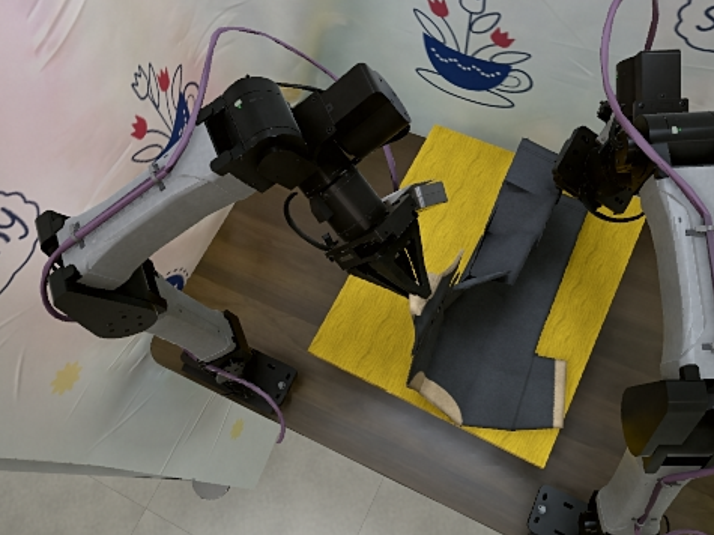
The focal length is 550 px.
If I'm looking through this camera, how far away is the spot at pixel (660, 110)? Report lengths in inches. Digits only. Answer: 20.5
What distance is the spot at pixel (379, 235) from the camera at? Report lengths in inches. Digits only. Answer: 20.0
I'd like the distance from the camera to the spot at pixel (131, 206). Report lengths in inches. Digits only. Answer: 19.3
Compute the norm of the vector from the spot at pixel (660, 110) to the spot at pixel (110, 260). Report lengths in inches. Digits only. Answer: 21.0
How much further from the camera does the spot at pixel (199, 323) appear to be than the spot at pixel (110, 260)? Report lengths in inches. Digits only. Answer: 7.8
